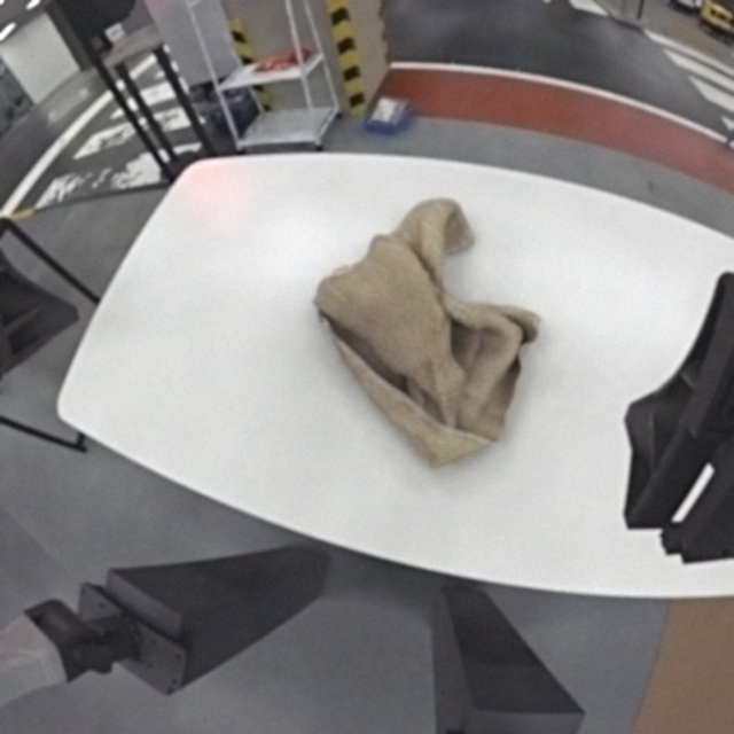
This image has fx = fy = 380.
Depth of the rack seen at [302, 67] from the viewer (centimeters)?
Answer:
~139.4 cm
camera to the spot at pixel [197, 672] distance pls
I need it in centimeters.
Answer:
~38.2 cm
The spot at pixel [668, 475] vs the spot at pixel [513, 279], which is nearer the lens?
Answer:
the spot at pixel [668, 475]
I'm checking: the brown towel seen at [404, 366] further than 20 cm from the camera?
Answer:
yes
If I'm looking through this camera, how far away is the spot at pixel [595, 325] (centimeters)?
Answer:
~41.7 cm
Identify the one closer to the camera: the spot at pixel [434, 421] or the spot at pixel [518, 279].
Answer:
the spot at pixel [434, 421]
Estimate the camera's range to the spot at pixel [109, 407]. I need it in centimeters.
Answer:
~47.9 cm
